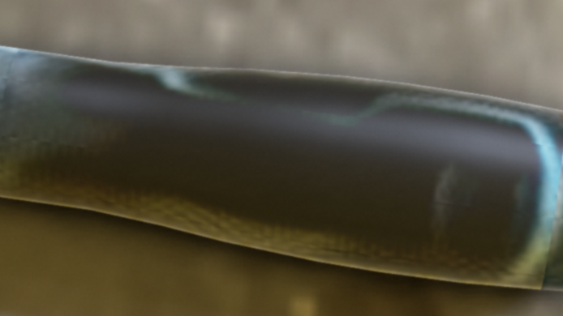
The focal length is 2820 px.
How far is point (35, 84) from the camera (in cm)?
44.1
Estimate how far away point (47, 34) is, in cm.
46.7
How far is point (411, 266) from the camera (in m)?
0.45
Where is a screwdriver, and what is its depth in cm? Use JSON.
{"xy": [107, 131], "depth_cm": 43.9}
